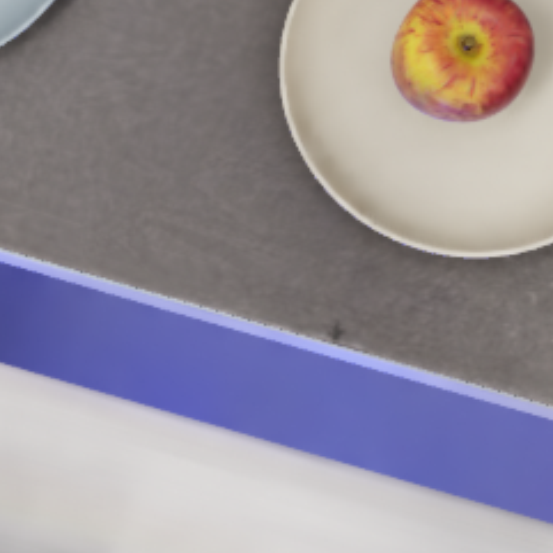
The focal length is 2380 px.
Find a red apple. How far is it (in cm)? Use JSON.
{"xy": [471, 28], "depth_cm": 117.3}
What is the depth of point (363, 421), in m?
1.917
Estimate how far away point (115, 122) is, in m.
1.211
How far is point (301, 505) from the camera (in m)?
1.154
